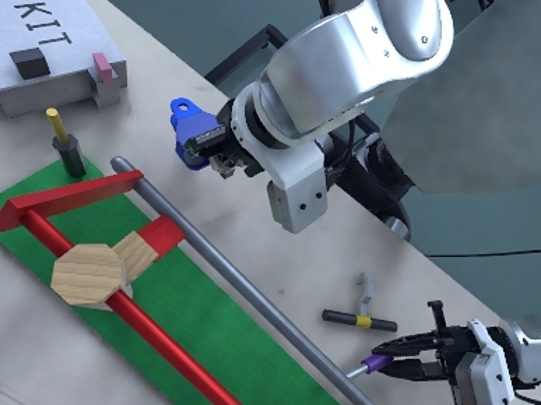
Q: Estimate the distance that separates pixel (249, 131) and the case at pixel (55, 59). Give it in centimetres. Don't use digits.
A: twenty-five centimetres
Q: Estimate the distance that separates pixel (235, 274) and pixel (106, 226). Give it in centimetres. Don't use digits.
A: nineteen centimetres
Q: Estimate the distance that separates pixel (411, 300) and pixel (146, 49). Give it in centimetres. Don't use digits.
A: fifty-three centimetres
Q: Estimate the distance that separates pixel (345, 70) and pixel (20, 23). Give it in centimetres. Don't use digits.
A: thirty-six centimetres
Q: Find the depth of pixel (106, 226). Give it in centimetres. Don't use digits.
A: thirty-three centimetres
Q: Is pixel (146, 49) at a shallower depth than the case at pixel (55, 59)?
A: no
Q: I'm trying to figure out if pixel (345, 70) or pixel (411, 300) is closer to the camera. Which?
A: pixel (345, 70)
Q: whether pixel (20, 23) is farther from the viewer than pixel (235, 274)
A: yes
